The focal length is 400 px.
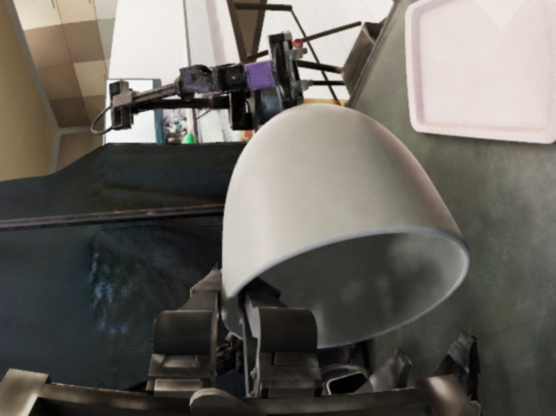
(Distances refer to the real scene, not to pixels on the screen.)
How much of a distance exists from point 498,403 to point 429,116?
0.306 metres

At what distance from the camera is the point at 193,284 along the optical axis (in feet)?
2.844

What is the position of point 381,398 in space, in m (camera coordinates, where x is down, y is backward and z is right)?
(0.057, -0.108, 0.033)

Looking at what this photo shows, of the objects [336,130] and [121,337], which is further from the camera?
[121,337]

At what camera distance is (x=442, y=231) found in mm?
146

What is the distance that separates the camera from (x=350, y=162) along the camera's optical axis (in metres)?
0.161

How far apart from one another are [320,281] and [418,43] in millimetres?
315

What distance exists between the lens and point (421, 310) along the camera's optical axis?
21.7 centimetres

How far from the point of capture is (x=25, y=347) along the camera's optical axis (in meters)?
0.719

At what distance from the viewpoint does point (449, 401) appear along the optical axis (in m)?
0.107

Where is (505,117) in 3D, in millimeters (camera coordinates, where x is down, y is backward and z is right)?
(-79, -305, 203)

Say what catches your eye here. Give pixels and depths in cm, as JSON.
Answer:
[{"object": "tray", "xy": [493, 47], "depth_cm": 30.4}, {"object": "grey pot", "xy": [371, 240], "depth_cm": 25.8}]

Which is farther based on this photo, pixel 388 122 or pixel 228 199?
pixel 388 122

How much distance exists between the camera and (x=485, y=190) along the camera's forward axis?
0.343 m

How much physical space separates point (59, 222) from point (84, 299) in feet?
0.604

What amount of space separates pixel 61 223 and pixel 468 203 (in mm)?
779

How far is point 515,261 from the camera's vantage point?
0.306 meters

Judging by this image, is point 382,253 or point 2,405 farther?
point 382,253
